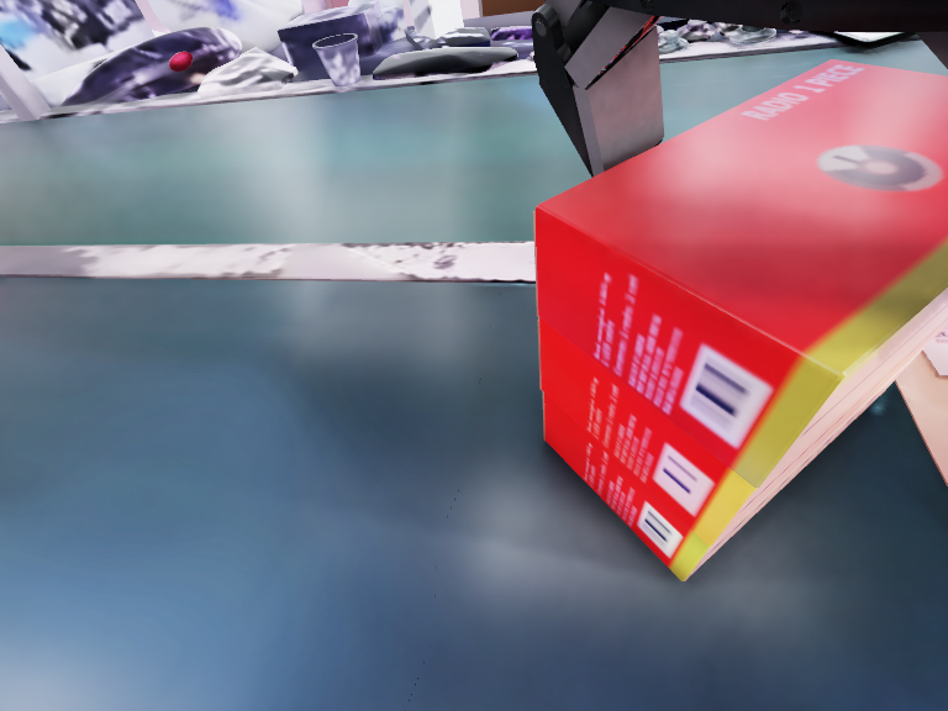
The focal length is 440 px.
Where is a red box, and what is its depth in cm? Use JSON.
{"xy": [789, 264], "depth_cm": 9.6}
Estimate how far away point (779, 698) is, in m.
0.148
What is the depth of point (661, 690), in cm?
15.4
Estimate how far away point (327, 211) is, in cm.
42.7
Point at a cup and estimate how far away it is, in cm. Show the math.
Position in the image: (346, 59)
Opposite edges: (334, 35), (338, 86)
Size in the image = sqrt((338 - 334)^2 + (86 - 35)^2) = 51 px
Real size: about 7.7 cm
Depth = focal length * real size / size in the image = 440 * 7.7 / 51 = 66.4 cm
